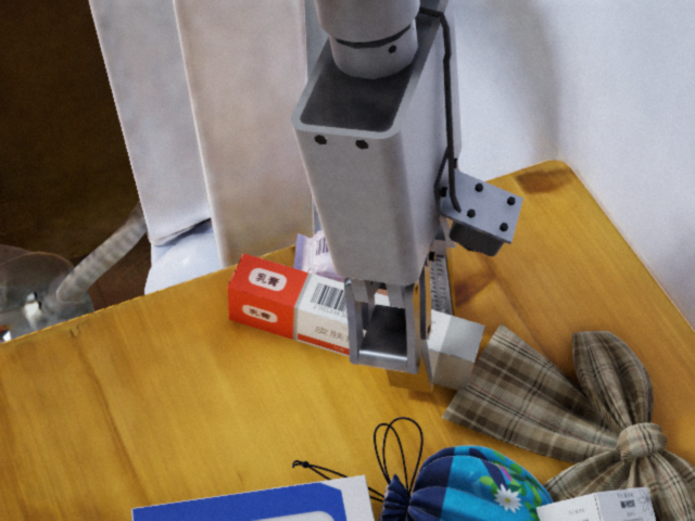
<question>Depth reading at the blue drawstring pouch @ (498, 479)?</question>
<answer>Approximately 0.539 m.</answer>
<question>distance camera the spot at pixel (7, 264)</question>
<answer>Approximately 1.151 m.</answer>
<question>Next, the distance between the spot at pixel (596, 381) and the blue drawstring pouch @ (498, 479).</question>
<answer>Approximately 0.090 m.</answer>
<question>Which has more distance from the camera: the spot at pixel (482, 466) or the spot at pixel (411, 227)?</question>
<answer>The spot at pixel (482, 466).</answer>
